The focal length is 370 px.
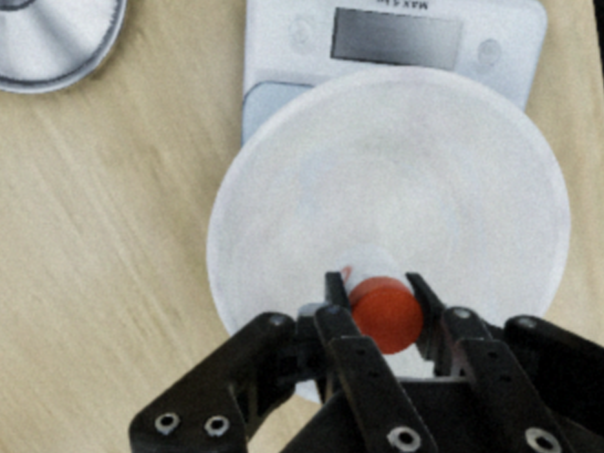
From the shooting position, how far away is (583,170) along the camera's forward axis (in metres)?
0.230

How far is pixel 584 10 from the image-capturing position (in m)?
0.210

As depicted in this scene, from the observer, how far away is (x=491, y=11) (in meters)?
0.192

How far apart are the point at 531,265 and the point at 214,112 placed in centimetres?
18.2

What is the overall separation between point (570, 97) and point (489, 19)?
0.235ft

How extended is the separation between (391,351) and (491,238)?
0.089 metres

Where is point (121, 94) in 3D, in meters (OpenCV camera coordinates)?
(-0.101, -0.072, 0.212)

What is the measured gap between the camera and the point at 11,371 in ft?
0.826

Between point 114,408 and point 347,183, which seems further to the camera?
point 114,408

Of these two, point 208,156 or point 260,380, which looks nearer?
point 260,380

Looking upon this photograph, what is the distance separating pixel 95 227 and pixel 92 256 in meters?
0.020

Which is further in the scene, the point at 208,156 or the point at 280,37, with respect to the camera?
the point at 208,156

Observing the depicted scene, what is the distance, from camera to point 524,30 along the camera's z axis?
0.195 m

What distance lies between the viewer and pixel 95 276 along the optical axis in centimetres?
23.7

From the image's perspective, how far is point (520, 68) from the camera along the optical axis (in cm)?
19.9

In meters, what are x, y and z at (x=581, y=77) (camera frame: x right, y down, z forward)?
(0.155, -0.082, 0.218)

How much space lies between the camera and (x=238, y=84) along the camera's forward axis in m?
0.213

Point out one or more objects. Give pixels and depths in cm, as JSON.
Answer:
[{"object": "small white bottle", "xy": [374, 258], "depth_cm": 16.0}]
